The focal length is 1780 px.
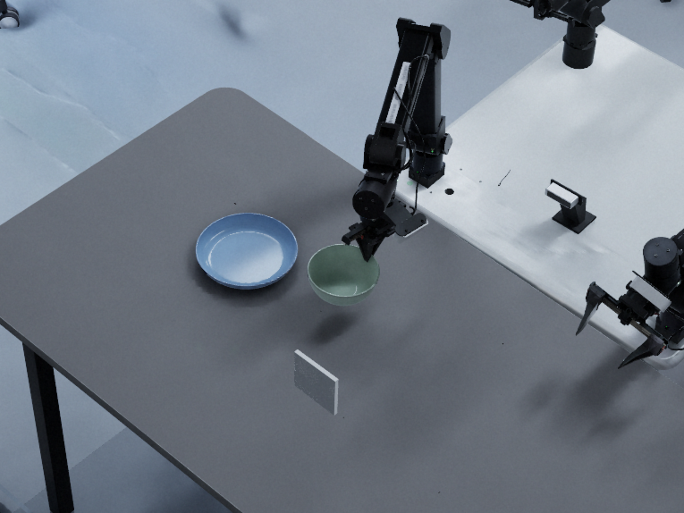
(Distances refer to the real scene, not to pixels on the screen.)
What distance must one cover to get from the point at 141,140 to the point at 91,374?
0.64 meters

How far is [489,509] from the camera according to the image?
9.980ft

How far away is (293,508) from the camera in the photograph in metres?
3.04

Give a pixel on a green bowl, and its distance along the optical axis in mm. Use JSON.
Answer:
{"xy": [338, 281], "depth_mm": 3336}

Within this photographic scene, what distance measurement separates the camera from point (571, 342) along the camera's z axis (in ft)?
10.87

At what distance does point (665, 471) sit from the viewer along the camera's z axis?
10.193 feet

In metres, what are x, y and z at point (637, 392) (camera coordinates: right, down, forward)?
(0.537, 0.248, 3.230)

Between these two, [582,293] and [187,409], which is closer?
[187,409]

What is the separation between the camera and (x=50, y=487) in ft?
12.65

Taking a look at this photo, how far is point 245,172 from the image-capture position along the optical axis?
361.9cm

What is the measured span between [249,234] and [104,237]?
0.935ft

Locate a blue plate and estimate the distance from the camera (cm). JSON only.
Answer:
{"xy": [218, 250], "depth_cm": 345.4}

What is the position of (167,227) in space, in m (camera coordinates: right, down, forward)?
(-0.343, -0.057, 3.503)

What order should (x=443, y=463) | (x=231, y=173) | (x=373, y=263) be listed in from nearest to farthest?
(x=443, y=463) < (x=373, y=263) < (x=231, y=173)

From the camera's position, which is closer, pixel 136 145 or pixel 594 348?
pixel 594 348

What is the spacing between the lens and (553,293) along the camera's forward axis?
3399mm

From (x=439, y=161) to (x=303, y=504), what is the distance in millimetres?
843

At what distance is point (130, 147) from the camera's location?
3.66m

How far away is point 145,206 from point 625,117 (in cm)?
102.3
